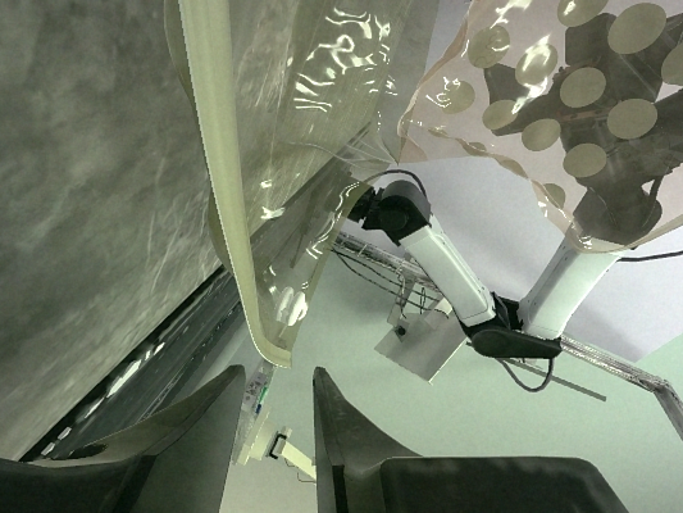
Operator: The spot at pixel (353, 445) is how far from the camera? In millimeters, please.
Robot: 68
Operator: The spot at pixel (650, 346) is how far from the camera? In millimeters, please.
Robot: 863
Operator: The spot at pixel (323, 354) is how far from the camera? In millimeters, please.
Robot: 1410
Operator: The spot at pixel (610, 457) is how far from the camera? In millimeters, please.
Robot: 1263
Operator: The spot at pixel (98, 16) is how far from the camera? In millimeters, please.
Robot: 84
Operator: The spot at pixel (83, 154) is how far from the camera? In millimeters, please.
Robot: 97
